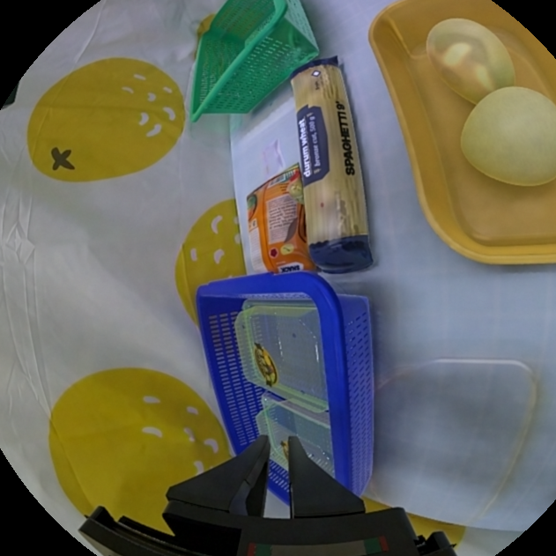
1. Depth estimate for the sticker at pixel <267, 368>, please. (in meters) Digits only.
0.272
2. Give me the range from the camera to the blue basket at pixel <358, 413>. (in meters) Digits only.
0.196
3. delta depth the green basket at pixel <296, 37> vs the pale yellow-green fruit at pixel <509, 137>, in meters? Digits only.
0.120
